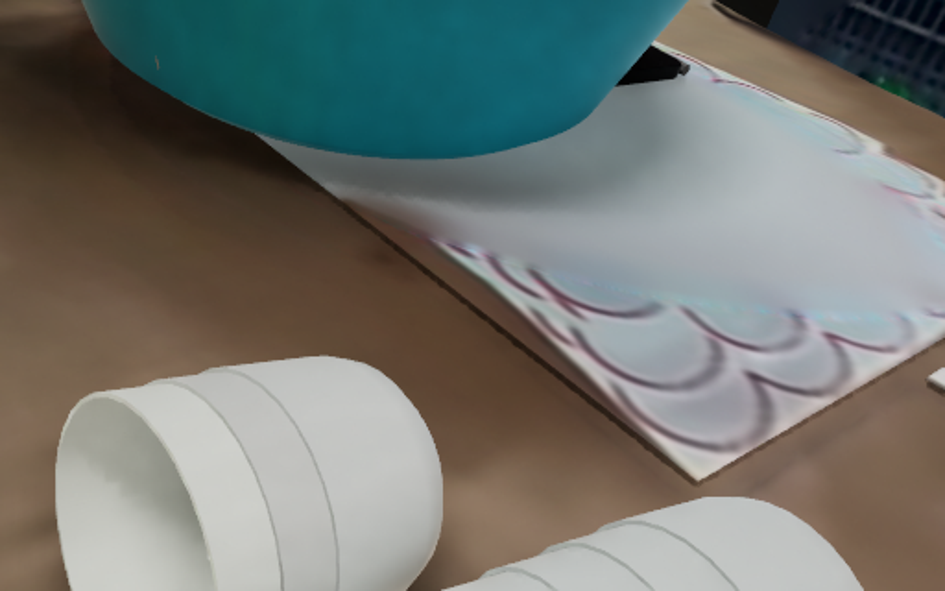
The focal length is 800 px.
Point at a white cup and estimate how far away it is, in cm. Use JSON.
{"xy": [312, 542], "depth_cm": 10.4}
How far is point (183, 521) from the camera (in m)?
0.14
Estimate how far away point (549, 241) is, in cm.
24.7
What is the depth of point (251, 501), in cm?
10.0
